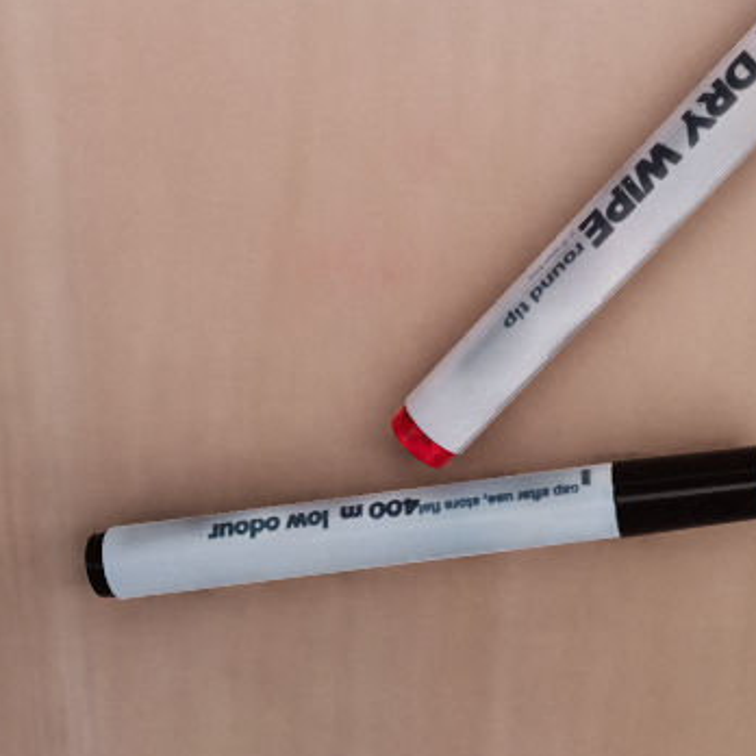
**Question:** Please tell me the depth of the black-capped marker at (x=363, y=520) as seen from the camera. Report lengths in cm.
**Answer:** 33.6 cm

**Question:** How wide is the black-capped marker at (x=363, y=520), so I know how far to open the claw, in cm?
**Answer:** 1.5 cm

**Question:** longest dimension the black-capped marker at (x=363, y=520)
Report lengths in cm.
**Answer:** 11.3 cm

**Question:** Depth of the red-capped marker at (x=431, y=411) from the viewer, in cm?
**Answer:** 32.4 cm

